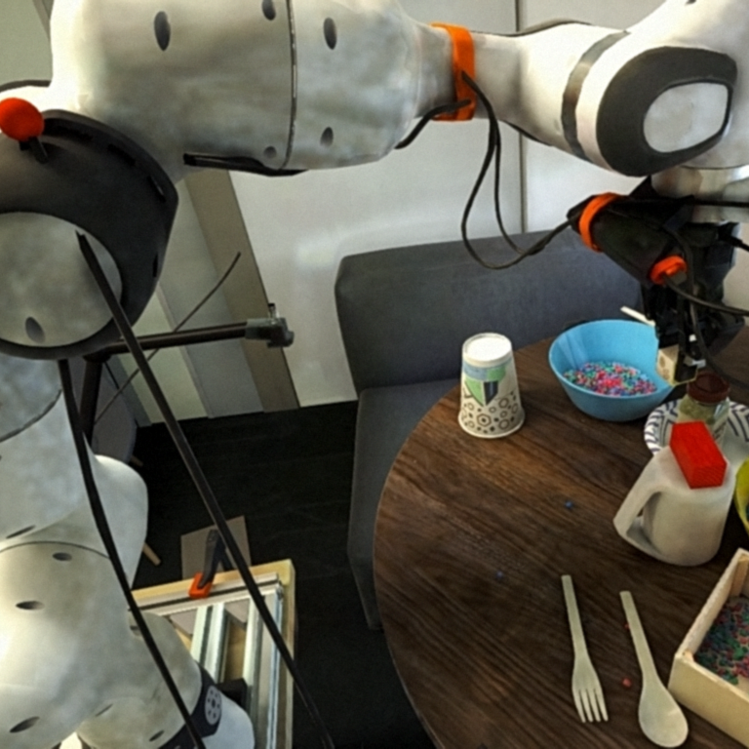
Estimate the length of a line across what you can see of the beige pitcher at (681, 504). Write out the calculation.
True size ≈ 9.1 cm
Edges: (630, 491), (726, 517)
Size in the image = √((726 − 630)² + (517 − 491)²) = 99 px
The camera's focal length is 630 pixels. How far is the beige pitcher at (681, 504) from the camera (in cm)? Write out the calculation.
Distance = focal length × true size / size in the image = 630 × 9.1 / 99 = 57.9 cm
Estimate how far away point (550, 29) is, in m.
0.508
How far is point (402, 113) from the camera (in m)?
0.375
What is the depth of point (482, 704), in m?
0.543
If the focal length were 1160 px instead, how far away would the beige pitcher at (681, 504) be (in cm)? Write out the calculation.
Distance = focal length × true size / size in the image = 1160 × 9.1 / 99 = 106.6 cm
